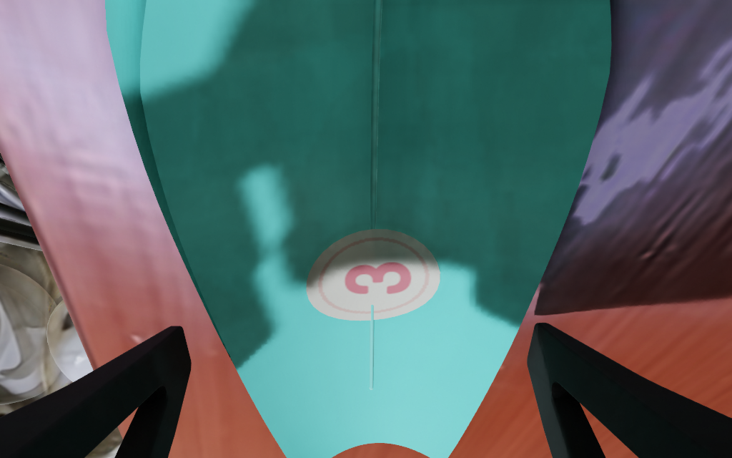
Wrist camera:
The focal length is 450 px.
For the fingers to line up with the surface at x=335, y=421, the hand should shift 0.9 cm to the left.
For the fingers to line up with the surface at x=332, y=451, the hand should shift 1.1 cm to the left.
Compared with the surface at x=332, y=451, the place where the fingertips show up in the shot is higher.
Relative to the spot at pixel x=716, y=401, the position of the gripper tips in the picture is higher.
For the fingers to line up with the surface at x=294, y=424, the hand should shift 2.1 cm to the left.
